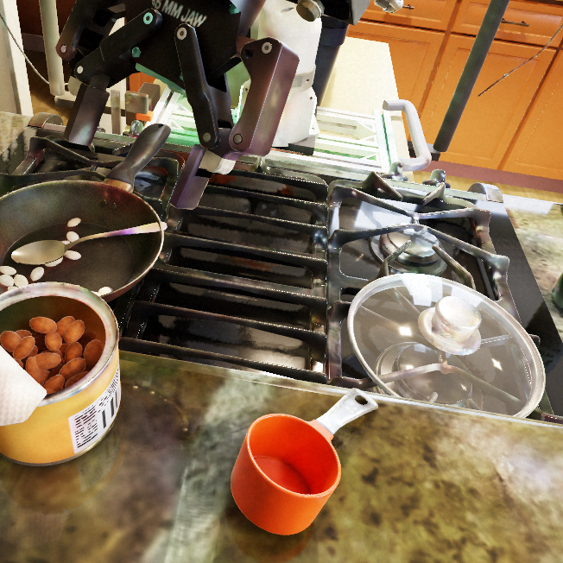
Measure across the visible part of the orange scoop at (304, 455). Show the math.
Physical span ≈ 5.2 cm
Edges: (249, 427), (340, 474)
Span in the image = √((340 - 249)² + (474 - 427)²) = 102 px
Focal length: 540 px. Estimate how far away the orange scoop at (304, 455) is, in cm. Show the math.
Distance = focal length · physical span / span in the image = 540 · 5.2 / 102 = 27.5 cm
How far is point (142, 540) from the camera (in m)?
0.280
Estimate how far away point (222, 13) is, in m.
0.288
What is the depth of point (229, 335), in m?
0.604
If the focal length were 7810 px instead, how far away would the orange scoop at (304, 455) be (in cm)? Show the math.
Distance = focal length · physical span / span in the image = 7810 · 5.2 / 102 = 398.2 cm
